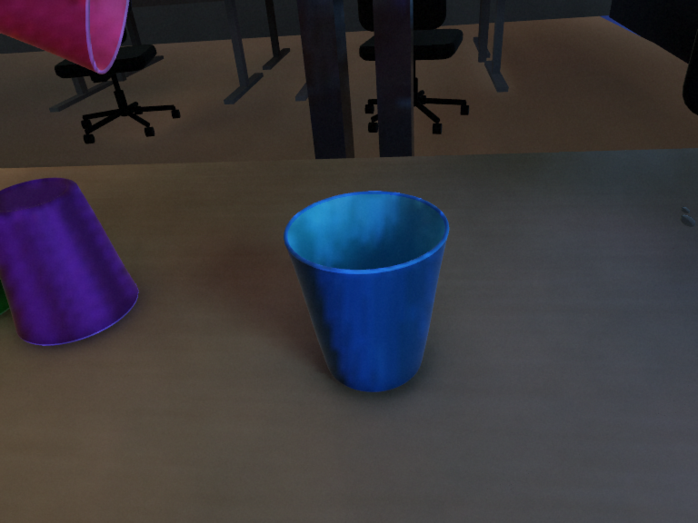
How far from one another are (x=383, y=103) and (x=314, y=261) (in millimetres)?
475

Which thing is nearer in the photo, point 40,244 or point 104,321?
point 40,244

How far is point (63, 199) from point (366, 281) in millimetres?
194

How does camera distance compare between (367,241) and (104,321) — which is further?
(104,321)

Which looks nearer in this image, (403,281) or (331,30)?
(403,281)

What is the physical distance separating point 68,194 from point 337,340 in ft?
0.599

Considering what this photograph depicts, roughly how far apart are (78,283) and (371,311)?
7.46 inches

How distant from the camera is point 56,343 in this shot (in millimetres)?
311

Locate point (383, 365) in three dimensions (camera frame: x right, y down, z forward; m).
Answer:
(0.017, 0.050, 0.245)

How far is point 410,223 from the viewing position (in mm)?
265

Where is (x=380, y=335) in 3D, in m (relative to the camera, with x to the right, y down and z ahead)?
(0.014, 0.033, 0.231)

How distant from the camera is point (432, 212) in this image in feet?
0.821

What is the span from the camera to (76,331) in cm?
31.1

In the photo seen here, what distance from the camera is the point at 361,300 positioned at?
0.217 m

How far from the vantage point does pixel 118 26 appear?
27.8 centimetres

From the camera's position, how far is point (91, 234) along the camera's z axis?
1.012 ft

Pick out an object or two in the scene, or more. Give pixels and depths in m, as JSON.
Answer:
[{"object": "blue plastic cup", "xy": [366, 264], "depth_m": 0.285}, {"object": "purple plastic cup", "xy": [67, 251], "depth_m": 0.296}]

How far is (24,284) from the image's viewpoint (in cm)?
29.5
